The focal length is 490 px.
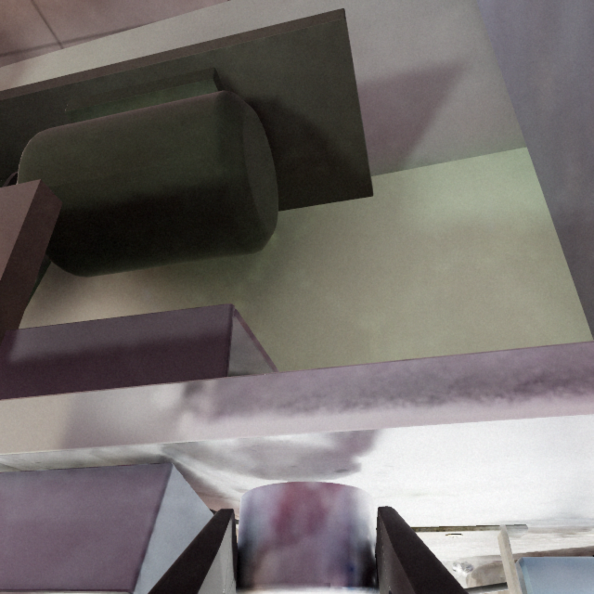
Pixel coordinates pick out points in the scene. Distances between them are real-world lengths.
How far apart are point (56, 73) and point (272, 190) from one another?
760 mm

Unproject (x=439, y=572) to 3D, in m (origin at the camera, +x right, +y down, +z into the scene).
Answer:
(0.021, 0.041, 0.073)

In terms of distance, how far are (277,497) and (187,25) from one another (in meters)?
1.00

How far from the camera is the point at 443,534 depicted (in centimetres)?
20.2

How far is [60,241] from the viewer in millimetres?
398

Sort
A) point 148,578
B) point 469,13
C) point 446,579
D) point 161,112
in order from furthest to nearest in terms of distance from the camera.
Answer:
point 469,13 > point 161,112 > point 148,578 > point 446,579

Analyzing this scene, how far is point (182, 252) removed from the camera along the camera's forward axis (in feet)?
1.32

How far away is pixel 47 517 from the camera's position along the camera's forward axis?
10.4cm

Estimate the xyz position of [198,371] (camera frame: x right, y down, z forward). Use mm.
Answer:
(-31, 23, 154)

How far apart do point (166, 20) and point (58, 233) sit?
0.74 metres

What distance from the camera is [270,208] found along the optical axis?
16.85 inches

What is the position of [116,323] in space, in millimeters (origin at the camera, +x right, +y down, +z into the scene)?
(-63, 9, 172)

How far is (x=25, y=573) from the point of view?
0.314 feet

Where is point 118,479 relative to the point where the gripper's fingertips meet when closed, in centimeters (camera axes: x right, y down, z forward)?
(-4.1, -0.9, 0.5)

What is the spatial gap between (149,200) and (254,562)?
31.7cm

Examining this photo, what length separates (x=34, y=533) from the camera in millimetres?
102

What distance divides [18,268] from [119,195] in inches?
7.61

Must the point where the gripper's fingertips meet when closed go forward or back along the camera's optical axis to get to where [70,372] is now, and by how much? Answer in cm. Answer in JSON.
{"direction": "forward", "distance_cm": 6.3}

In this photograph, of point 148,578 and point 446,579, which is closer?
point 446,579

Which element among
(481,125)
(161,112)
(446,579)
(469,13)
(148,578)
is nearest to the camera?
(446,579)

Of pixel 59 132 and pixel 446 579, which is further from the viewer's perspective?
pixel 59 132

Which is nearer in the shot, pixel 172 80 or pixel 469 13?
pixel 172 80

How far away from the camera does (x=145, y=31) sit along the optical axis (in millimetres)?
947

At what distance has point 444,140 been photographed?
1.934ft

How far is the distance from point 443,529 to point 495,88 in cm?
57.7

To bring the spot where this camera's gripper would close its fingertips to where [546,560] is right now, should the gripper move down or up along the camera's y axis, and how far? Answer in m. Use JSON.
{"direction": "down", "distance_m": 0.051}

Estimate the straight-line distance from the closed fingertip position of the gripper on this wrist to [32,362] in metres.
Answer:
0.12
